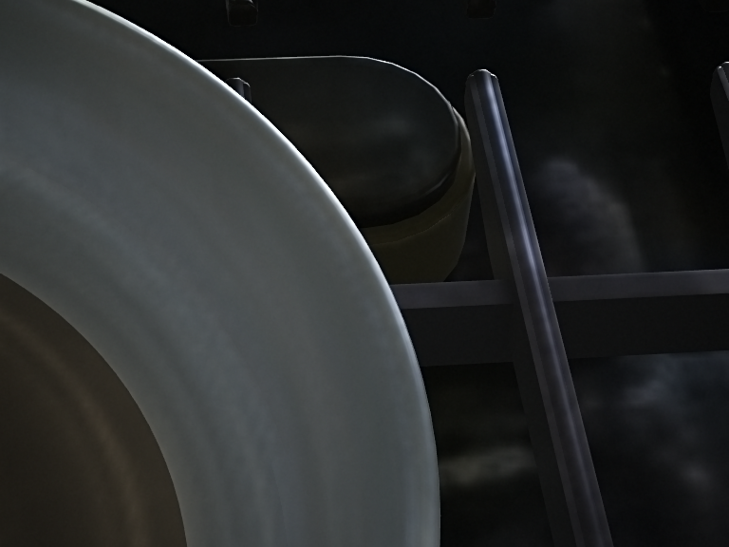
range to the grate at x=641, y=315 = 378 mm
the spot at x=284, y=327 range from camera = 327 mm
foreground pick, the spot at x=398, y=454 vs the spot at x=61, y=162 = The spot at x=398, y=454
Euclidean the spot at x=175, y=158–the grate at x=641, y=315 = 104 mm
the spot at x=175, y=158 distance to camera = 346 mm
camera range to the spot at x=287, y=278 = 327 mm
